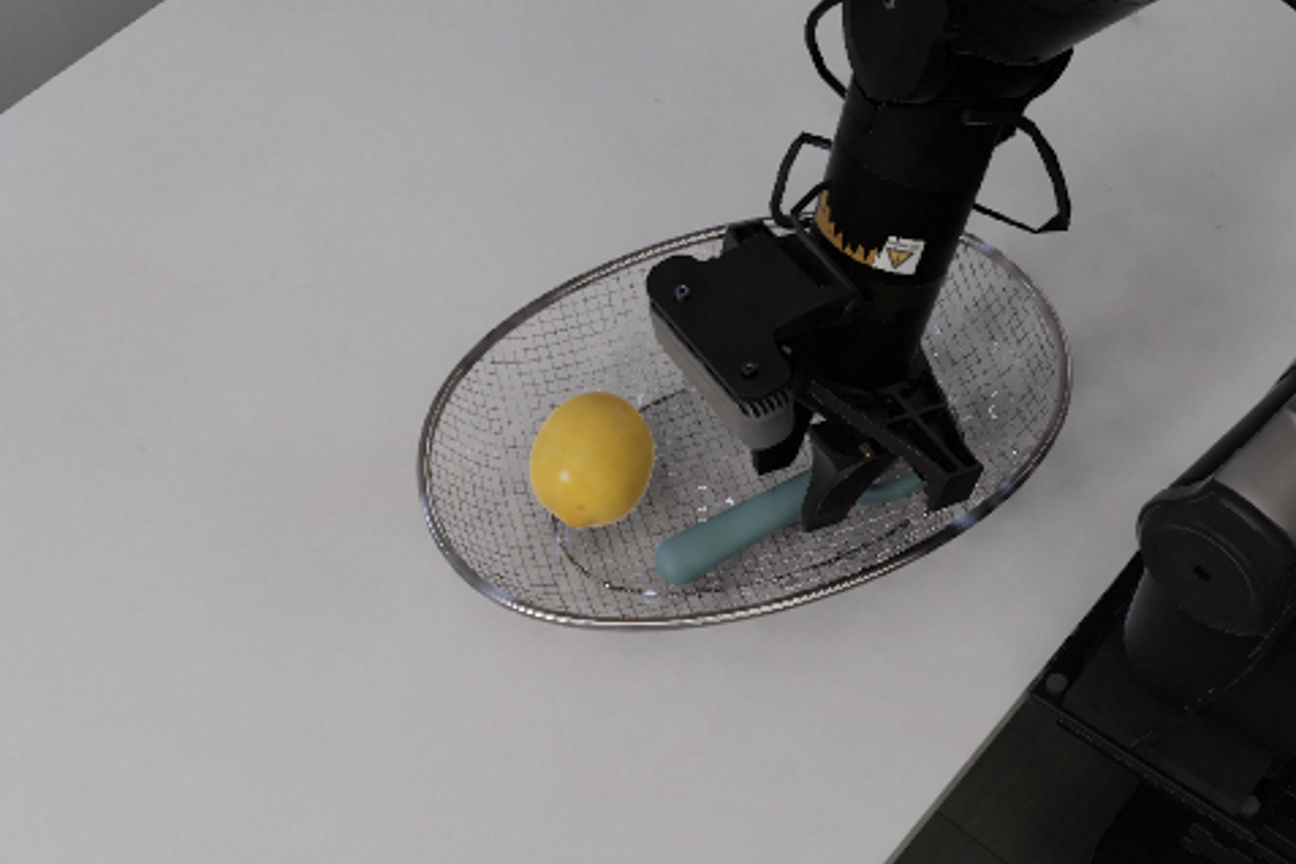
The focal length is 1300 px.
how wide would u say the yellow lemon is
5.8 cm

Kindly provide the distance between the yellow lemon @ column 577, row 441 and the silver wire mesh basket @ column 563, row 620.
9.3 cm

